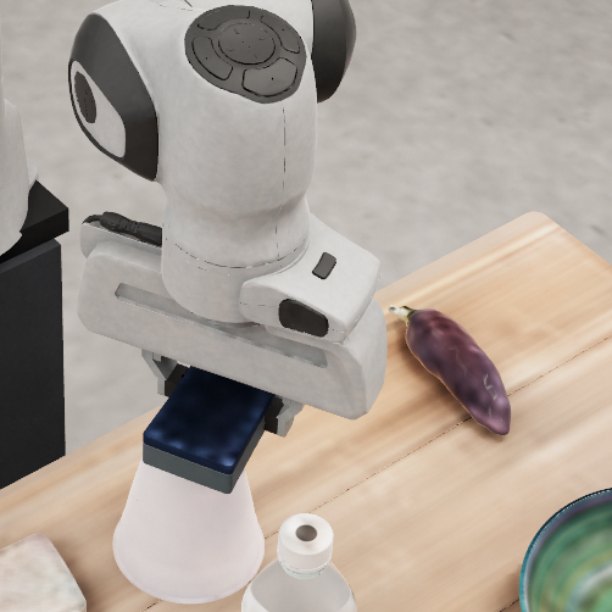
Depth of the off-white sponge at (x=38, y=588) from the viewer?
It's 1.38 metres away.
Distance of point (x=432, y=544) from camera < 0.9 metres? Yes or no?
No.
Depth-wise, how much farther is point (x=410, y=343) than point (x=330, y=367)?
Point (x=410, y=343) sits 0.34 metres further back.
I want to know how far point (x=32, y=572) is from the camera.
I'd estimate 1.39 metres.
